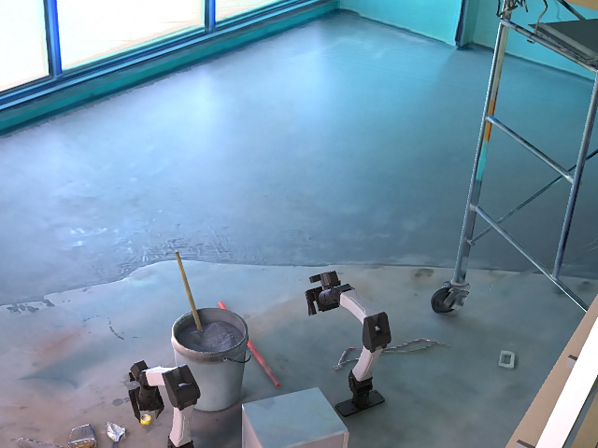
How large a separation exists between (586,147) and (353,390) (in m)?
1.27

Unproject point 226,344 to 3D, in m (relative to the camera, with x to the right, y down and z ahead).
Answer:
(-0.277, 0.463, 3.689)

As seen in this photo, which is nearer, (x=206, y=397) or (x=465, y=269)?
(x=206, y=397)

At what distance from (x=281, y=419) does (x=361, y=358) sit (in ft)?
1.47

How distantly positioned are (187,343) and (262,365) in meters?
0.42

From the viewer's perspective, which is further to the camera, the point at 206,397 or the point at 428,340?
the point at 428,340

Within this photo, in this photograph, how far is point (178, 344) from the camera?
3604 millimetres

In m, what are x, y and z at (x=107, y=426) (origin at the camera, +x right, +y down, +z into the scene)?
(-0.720, 0.762, 3.629)

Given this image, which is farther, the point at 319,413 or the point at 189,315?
the point at 189,315

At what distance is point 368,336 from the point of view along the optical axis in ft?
11.64

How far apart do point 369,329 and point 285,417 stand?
0.45m

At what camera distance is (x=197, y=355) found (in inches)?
140.85

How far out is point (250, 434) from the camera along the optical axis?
3408mm

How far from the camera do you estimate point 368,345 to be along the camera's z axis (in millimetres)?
3562

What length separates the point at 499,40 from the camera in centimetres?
371.0

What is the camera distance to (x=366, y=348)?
140.92 inches

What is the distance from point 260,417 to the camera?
133.60 inches
